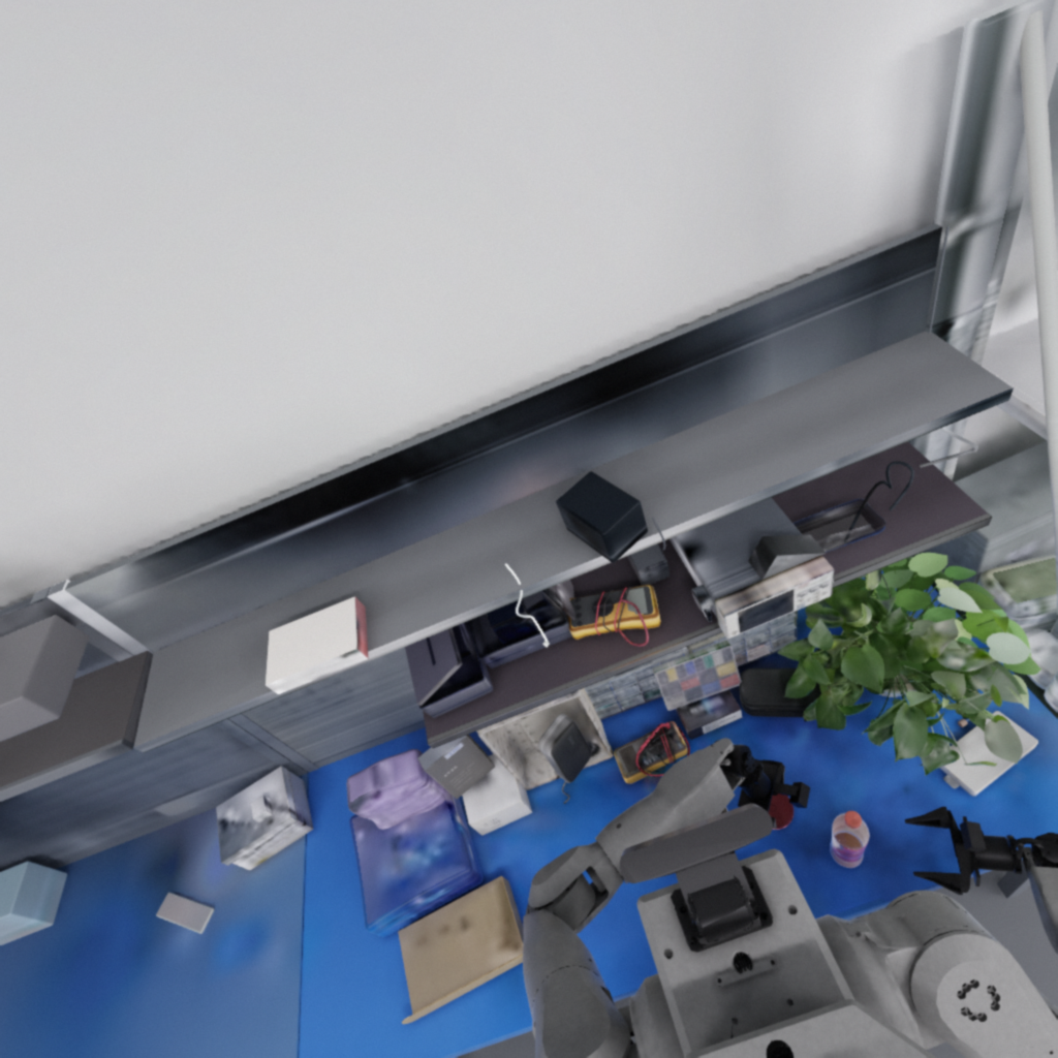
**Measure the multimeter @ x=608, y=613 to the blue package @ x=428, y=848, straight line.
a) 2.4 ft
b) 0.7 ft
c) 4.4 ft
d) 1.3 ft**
a

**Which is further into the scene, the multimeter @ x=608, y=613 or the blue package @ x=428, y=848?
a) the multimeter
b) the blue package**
b

